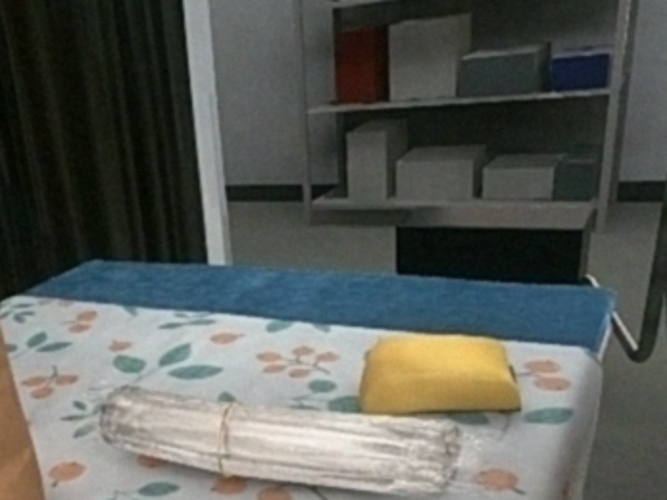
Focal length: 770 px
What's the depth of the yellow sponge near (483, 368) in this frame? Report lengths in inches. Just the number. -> 21.6
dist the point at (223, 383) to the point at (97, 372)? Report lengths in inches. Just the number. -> 4.7
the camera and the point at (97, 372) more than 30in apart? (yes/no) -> No.
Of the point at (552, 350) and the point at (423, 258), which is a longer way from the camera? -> point at (423, 258)
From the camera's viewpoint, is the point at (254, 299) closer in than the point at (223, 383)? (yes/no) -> No.
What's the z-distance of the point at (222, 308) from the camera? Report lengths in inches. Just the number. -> 30.3
